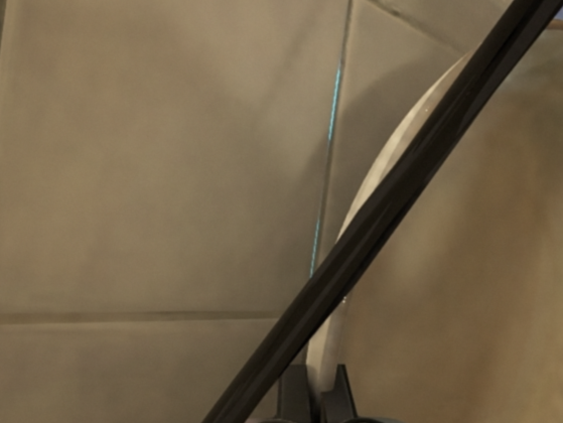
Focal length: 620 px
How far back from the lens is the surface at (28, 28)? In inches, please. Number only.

5.5

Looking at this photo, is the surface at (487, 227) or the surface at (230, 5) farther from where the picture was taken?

surface at (487, 227)

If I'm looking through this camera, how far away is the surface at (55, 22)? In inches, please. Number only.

5.7

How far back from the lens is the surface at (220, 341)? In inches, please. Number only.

7.3

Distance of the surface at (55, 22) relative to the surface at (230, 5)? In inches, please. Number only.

2.1

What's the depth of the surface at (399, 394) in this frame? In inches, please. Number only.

8.2

